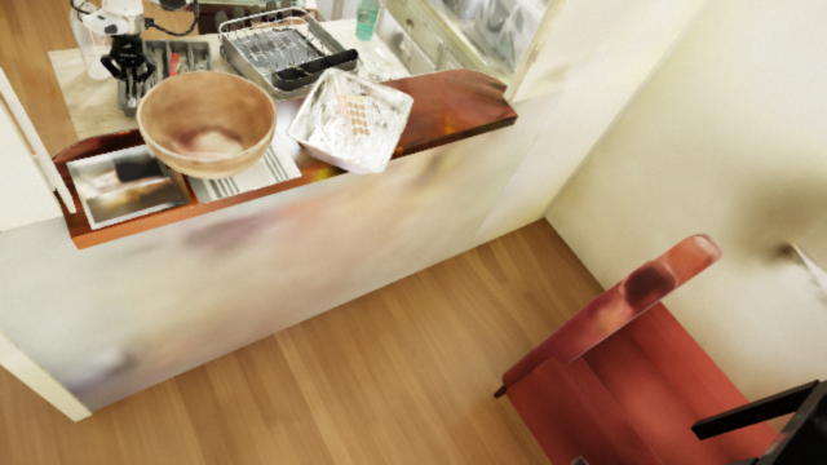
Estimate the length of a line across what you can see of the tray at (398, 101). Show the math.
Actual span ≈ 25.9 cm
Opposite edges: (303, 102), (398, 140)
Span in the image = √((398 − 303)² + (140 − 102)²) = 102 px
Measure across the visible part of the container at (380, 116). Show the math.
Actual span ≈ 20.0 cm
Opposite edges: (330, 99), (381, 149)
Span in the image = √((381 − 330)² + (149 − 99)²) = 71 px
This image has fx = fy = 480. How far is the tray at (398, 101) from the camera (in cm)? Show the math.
Distance = focal length × actual span / span in the image = 480 × 25.9 / 102 = 121.9 cm
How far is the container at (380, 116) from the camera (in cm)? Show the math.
Distance = focal length × actual span / span in the image = 480 × 20.0 / 71 = 135.2 cm
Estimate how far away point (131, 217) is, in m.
0.986
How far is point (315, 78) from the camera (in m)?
1.419
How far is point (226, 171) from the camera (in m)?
0.997
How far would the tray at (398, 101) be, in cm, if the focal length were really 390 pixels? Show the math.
Distance = focal length × actual span / span in the image = 390 × 25.9 / 102 = 99.0 cm
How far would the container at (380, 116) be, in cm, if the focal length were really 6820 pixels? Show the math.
Distance = focal length × actual span / span in the image = 6820 × 20.0 / 71 = 1921.1 cm
